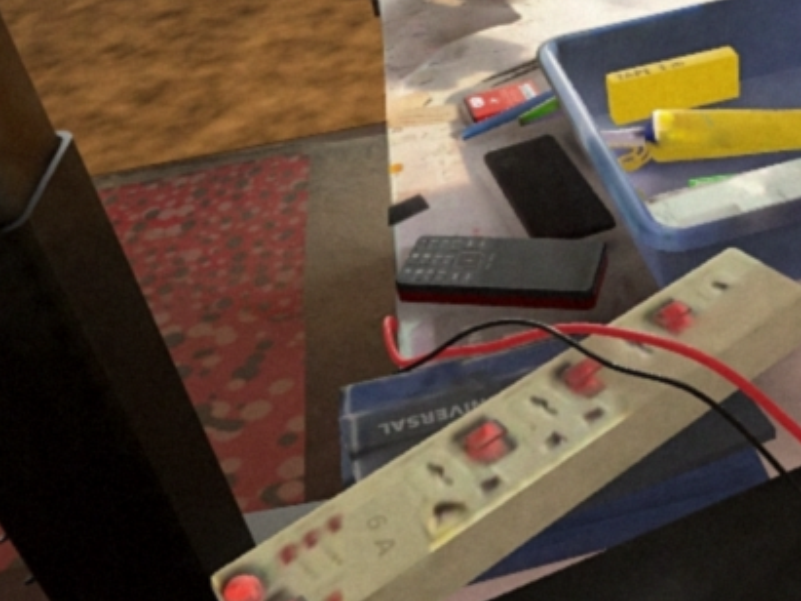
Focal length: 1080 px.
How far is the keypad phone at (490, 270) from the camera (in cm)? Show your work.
True span: about 11.4 cm
Opposite edges: (403, 267), (604, 276)
Span in pixels = sqrt((604 - 403)^2 + (276 - 267)^2) = 201 px
Depth = focal length * true span / span in pixels = 1080 * 11.4 / 201 = 61.3 cm
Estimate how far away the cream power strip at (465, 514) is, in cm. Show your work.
True span: about 5.5 cm
Opposite edges: (416, 445), (498, 560)
Span in pixels = sqrt((498 - 416)^2 + (560 - 445)^2) = 141 px
Depth = focal length * true span / span in pixels = 1080 * 5.5 / 141 = 42.1 cm
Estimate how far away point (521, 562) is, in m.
0.439
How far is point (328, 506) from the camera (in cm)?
40.6
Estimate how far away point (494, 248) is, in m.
0.609
